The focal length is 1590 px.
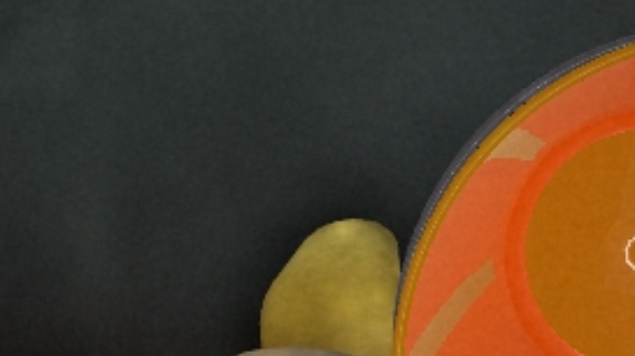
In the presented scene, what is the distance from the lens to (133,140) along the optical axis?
277mm

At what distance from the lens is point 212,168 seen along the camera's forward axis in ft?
0.91

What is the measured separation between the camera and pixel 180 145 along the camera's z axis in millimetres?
276

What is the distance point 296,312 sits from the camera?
9.83 inches

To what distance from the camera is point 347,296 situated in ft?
0.81

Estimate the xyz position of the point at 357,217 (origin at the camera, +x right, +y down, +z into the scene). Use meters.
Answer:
(0.007, 0.007, 0.275)

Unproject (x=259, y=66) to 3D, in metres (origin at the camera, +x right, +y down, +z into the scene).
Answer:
(-0.010, -0.019, 0.273)

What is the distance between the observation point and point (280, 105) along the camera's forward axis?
0.899 ft

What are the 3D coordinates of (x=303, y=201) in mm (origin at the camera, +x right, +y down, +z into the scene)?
(-2, 4, 276)

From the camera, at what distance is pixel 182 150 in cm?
27.6

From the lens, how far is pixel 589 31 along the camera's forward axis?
268mm

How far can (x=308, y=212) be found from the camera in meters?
0.28
